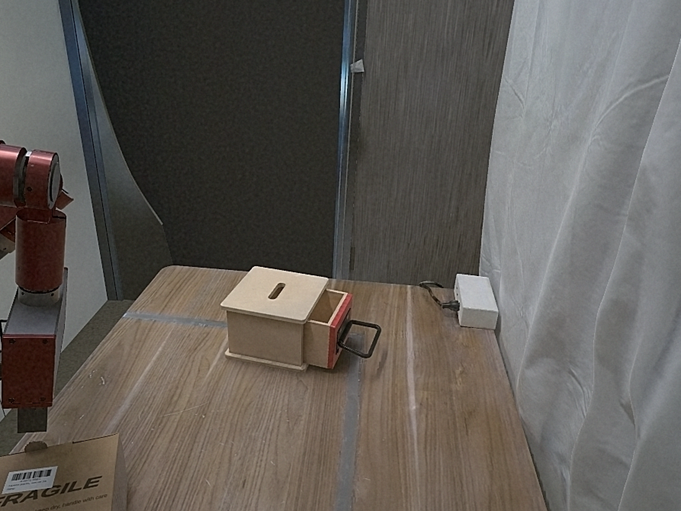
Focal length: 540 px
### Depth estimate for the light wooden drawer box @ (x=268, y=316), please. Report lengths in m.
0.896 m

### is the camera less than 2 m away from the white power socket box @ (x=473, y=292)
yes

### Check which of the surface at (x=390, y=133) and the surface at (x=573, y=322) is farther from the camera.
the surface at (x=390, y=133)

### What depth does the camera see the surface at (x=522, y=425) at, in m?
0.856 m

